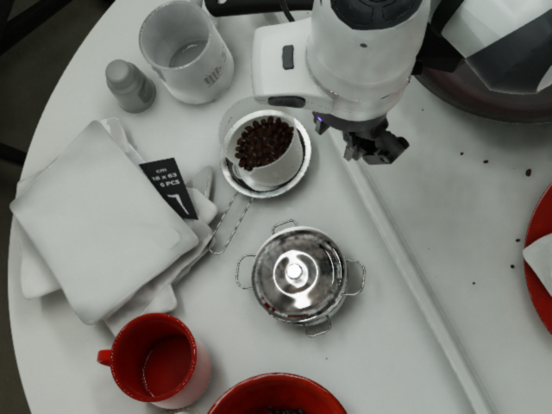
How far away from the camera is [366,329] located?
1348mm

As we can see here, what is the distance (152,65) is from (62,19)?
1.046 m

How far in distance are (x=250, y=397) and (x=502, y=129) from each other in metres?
0.386

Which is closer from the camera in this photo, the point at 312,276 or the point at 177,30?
the point at 312,276

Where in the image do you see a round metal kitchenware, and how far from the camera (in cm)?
[282,270], 133.1 cm

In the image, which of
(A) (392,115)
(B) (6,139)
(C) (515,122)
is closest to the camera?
(C) (515,122)

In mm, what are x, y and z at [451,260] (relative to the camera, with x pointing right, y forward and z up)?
(182, 1347, -56)

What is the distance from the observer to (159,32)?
4.703ft

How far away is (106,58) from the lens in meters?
1.511

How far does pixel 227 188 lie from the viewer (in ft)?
4.689

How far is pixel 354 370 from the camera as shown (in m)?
1.338

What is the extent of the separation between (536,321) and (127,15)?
592mm

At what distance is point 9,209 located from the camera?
228.6cm

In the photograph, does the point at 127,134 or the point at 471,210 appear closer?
the point at 471,210

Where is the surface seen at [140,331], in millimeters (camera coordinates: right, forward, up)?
(-140, 1341, -128)

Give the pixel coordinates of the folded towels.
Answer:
(105, 245)

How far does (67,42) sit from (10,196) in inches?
11.85

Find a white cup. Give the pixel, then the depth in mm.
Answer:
[200,67], 1387 mm

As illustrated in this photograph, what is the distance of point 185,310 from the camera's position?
139.7cm

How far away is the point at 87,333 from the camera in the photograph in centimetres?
141.3

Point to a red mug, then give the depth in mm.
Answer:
(154, 358), 1386 mm
